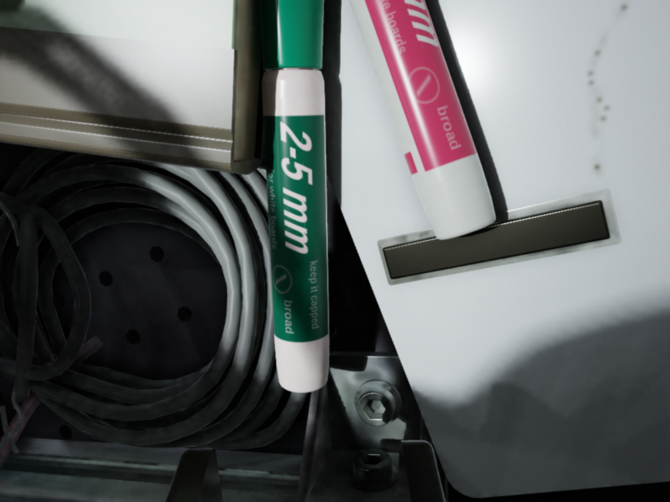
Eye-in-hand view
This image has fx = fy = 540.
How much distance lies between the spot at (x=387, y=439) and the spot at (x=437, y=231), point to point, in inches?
Approximately 3.5 inches.
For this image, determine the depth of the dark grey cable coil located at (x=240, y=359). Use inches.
Approximately 6.9 inches.
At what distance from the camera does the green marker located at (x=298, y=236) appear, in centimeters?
Approximately 15.0 centimeters.
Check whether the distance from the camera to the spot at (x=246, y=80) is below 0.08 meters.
No.
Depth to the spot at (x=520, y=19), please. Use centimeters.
Approximately 12.9 centimeters.
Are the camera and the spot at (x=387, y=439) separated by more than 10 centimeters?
Yes.
